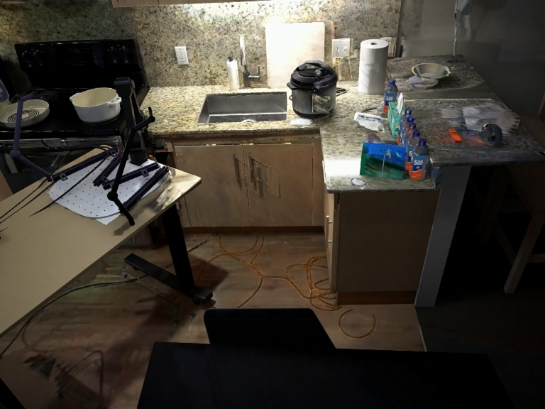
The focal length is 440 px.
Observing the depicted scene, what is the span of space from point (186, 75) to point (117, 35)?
0.48 metres

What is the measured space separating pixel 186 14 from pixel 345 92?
1.07 m

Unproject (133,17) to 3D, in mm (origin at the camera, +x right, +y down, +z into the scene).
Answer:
(-840, -1132, 2689)

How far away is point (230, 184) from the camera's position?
8.932 ft

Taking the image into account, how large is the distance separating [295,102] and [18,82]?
190.8cm

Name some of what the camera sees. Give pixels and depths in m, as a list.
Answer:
- cream pan [44, 111]: 2.609 m
- white pot [88, 107]: 2.374 m
- sink cabinet door [218, 175]: 2.684 m

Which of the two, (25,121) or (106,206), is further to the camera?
(25,121)

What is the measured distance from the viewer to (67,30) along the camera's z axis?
274.3 centimetres

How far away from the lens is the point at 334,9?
103.63 inches

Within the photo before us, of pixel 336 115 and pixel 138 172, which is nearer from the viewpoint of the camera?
pixel 138 172

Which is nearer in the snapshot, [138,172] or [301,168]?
[138,172]

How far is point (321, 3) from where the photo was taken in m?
2.61

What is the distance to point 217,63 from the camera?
9.340 feet

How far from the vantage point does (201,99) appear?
2.78 m

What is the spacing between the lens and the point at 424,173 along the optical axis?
1977 mm

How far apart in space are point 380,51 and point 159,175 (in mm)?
1439

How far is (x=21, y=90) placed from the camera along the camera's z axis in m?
3.00

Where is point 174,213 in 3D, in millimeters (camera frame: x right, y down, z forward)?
(-494, 45, 2232)
